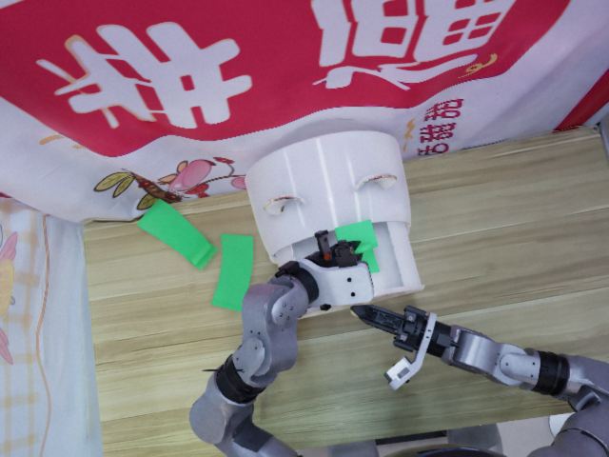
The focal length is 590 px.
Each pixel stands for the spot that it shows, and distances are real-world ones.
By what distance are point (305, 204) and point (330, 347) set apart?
0.328 meters

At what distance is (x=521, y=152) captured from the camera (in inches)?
43.24

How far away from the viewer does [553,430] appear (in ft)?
5.512

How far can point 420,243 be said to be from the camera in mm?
1083

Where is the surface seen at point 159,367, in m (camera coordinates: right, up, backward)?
(-0.269, -0.256, -1.083)

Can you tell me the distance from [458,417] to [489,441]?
10.2 centimetres

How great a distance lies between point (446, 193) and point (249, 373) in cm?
57.3

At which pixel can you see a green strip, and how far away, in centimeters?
(234, 258), 110.6 centimeters

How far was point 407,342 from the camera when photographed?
824mm

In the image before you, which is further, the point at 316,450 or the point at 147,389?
the point at 316,450

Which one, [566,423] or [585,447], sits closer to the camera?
[585,447]

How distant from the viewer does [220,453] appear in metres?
1.044

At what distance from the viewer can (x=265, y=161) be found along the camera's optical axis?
2.950 ft

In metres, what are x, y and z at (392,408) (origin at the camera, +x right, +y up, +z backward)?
(0.155, -0.318, -1.032)

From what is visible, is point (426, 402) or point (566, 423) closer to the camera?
point (566, 423)

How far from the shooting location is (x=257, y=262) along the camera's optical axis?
1.104m

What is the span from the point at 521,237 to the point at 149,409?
74.9cm

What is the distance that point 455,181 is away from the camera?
43.28 inches
